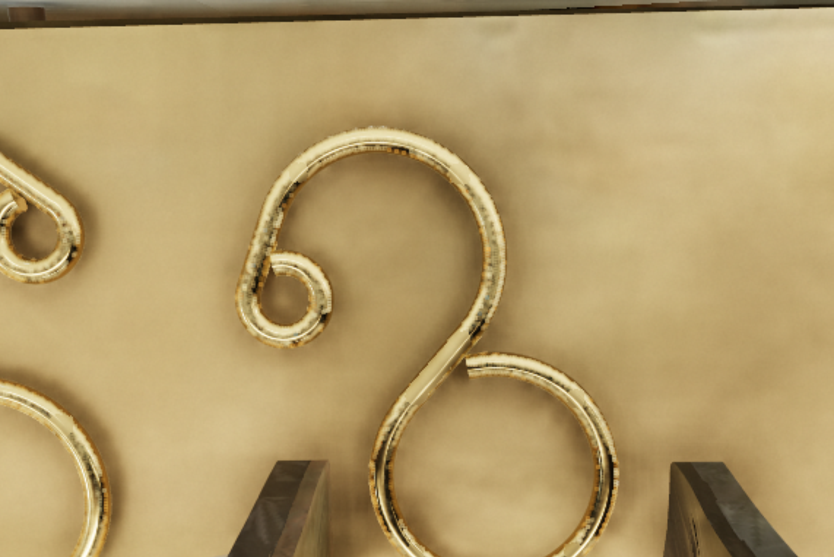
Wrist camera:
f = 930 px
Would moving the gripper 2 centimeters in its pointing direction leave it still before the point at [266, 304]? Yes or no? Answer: No.
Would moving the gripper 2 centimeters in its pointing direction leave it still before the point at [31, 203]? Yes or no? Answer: No.
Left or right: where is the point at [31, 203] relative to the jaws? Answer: Left.
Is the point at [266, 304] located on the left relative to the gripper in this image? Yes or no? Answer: Yes.
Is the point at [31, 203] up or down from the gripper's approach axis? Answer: Up.
